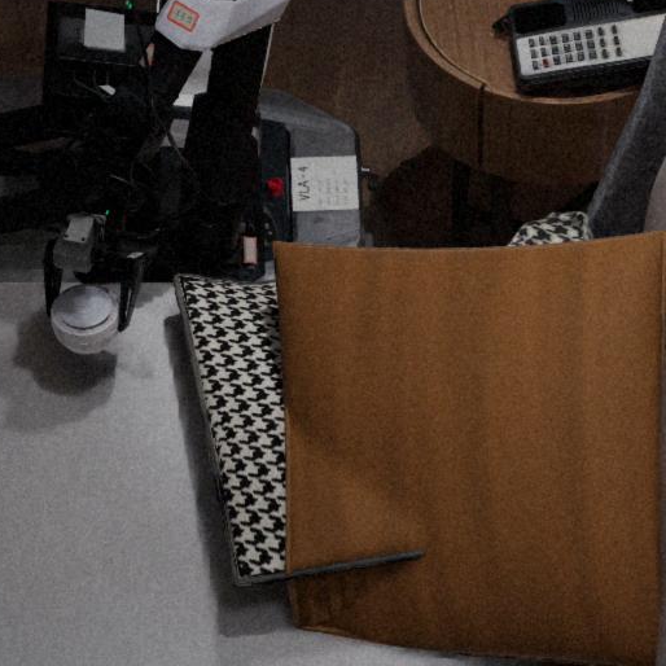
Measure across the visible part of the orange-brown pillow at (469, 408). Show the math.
Physical size ≈ 43.0 cm
Endpoints: (469, 247), (469, 656)
Size in pixels = 656 − 247 = 409 px
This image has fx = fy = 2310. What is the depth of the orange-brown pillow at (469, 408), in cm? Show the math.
Depth = focal length × physical size ÷ size in pixels = 2310 × 43.0 ÷ 409 = 242.9 cm
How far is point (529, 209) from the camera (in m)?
3.607
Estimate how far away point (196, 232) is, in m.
2.847
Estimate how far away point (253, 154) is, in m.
2.767
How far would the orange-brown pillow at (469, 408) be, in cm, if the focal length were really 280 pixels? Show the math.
Depth = focal length × physical size ÷ size in pixels = 280 × 43.0 ÷ 409 = 29.4 cm
